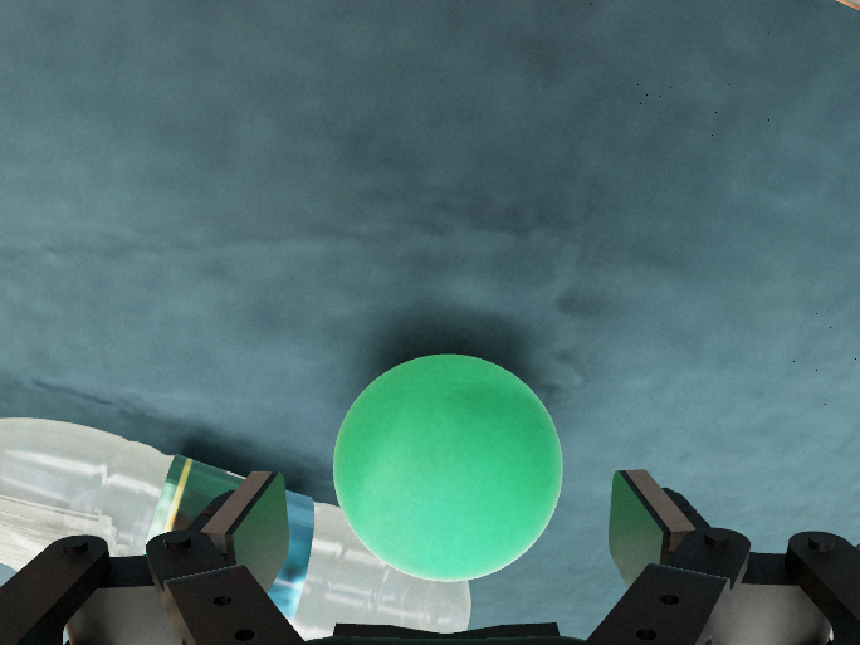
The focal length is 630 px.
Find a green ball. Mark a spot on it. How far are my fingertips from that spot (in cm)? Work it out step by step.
Where the fingertips would meet: at (448, 507), depth ≈ 14.7 cm
Green ball: at (444, 489), depth ≈ 14.0 cm
Ahead = object depth − fingertip depth = 14.0 − 14.7 = -0.7 cm
Right of the fingertips ≈ -0.1 cm
Down from the fingertips ≈ -0.6 cm
Total distance = √(ahead² + right² + down²) = √((-0.7)² + (-0.1)² + (-0.6)²) = 0.9 cm
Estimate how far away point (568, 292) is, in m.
0.168
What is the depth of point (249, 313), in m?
0.175
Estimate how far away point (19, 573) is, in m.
0.082
